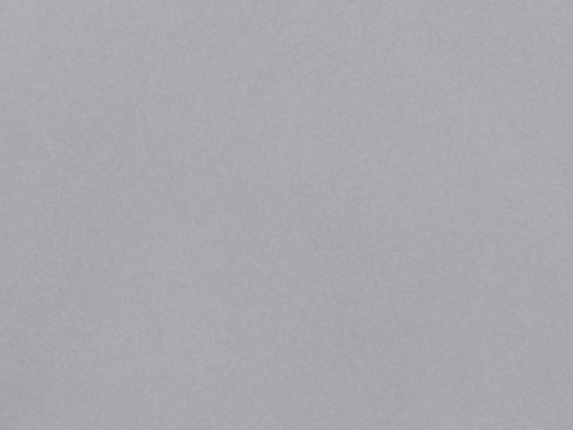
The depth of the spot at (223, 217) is 15 in.
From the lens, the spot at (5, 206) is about 13 in away.
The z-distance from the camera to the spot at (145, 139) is 15 in.
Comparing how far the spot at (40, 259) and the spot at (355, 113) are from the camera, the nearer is the spot at (40, 259).
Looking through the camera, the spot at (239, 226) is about 15 in away.
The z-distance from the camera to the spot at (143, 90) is 15 in.
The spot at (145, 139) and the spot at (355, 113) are 4 in apart.
